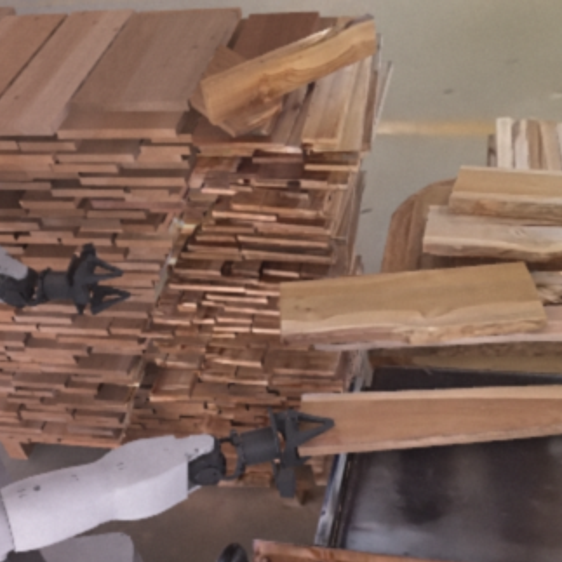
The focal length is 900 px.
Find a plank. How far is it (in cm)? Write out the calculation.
Position in the image: (392, 310)
Edge pixels: (280, 319), (539, 297)
Size in the image = sqrt((539 - 280)**2 + (319 - 297)**2) = 260 px
Physical size ~ 47.3 cm
Depth = focal length * physical size / size in the image = 900 * 47.3 / 260 = 163.7 cm
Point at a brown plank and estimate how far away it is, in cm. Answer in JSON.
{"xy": [470, 423], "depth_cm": 145.6}
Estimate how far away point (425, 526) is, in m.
1.375
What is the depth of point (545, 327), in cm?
159.9
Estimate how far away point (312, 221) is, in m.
1.852
